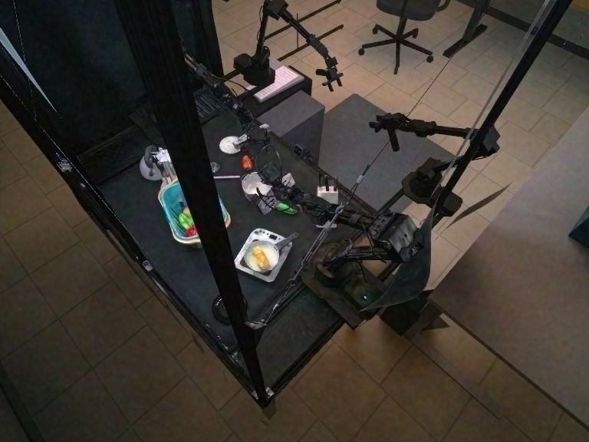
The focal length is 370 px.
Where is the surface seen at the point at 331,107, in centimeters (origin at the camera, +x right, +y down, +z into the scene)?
(28.7, -87.2, 285.1)

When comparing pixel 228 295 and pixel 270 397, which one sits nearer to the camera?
pixel 228 295

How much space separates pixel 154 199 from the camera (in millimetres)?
1422

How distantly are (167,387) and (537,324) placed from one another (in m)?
1.578

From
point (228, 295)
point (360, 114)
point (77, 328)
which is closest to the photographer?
point (228, 295)

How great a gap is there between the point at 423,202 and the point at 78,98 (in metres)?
1.351

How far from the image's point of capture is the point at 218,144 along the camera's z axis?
5.201 ft

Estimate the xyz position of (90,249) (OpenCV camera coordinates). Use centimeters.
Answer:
(-118.2, 16.2, 214.8)

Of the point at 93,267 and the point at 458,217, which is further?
the point at 93,267

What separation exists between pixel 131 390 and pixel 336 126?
6.858 ft

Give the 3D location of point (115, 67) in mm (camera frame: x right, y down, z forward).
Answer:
(-709, -606, 1465)

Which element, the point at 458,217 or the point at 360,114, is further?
the point at 360,114

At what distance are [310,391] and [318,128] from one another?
1442 mm

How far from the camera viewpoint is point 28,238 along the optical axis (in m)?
2.174

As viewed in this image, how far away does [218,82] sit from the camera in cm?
129.3

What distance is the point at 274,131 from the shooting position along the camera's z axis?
1.992m

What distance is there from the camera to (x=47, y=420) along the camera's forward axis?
1.679 metres

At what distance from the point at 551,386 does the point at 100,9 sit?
1919mm

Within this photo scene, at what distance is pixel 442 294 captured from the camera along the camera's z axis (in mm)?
1287

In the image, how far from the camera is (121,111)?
1.604 meters

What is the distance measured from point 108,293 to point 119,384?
1.591 ft

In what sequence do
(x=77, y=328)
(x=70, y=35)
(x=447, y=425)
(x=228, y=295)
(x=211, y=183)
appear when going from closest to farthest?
(x=211, y=183)
(x=228, y=295)
(x=70, y=35)
(x=447, y=425)
(x=77, y=328)

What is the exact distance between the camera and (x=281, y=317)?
1191mm
